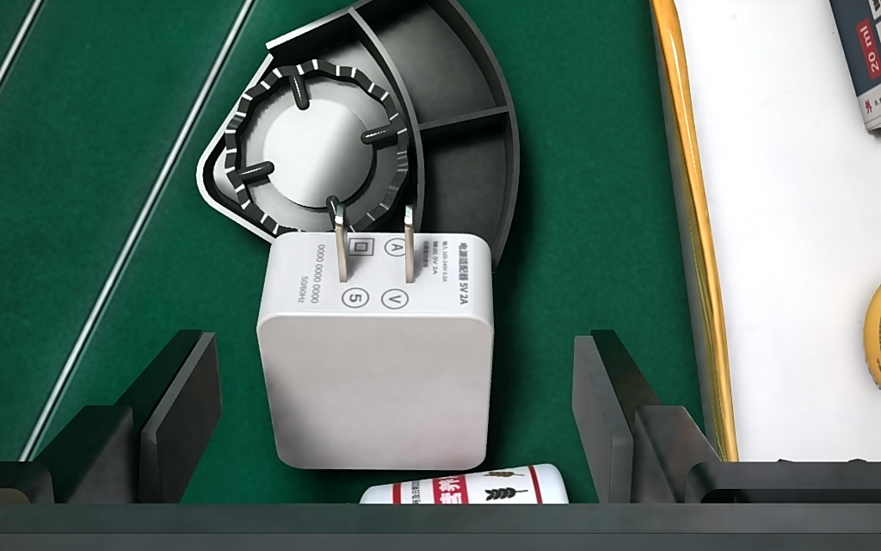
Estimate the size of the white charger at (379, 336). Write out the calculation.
True size ≈ 4.5 cm
Endpoints: (257, 335), (493, 338)
Size in pixels = √((493 − 257)² + (338 − 335)²) = 236 px
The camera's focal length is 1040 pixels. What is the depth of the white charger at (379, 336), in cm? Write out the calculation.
Depth = focal length × true size / size in pixels = 1040 × 4.5 / 236 = 19.8 cm
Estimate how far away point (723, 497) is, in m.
0.107
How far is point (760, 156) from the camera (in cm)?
24.8
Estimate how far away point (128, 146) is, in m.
0.251
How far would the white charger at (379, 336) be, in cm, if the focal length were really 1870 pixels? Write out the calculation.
Depth = focal length × true size / size in pixels = 1870 × 4.5 / 236 = 35.7 cm
